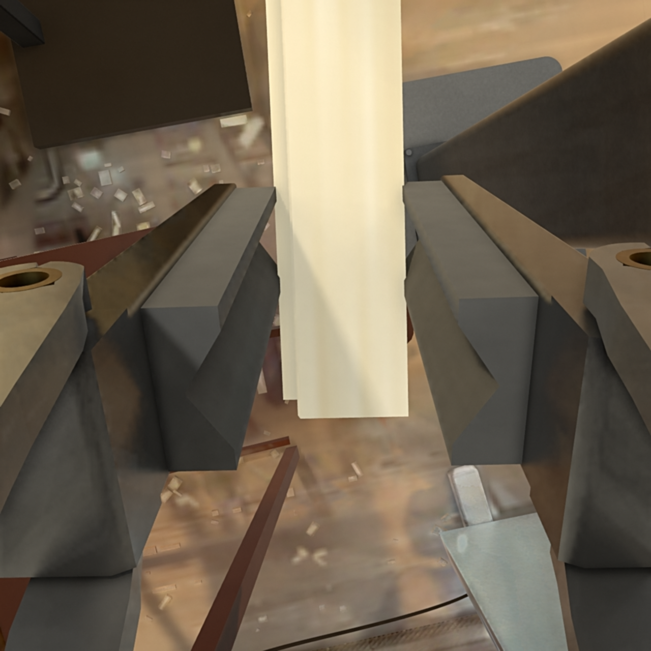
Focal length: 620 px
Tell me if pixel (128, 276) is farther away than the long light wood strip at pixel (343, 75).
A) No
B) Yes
A
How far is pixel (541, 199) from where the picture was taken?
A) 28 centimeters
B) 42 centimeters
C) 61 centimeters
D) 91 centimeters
C
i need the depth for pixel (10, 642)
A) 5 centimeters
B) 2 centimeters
A
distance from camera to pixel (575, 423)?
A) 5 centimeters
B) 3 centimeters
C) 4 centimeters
A
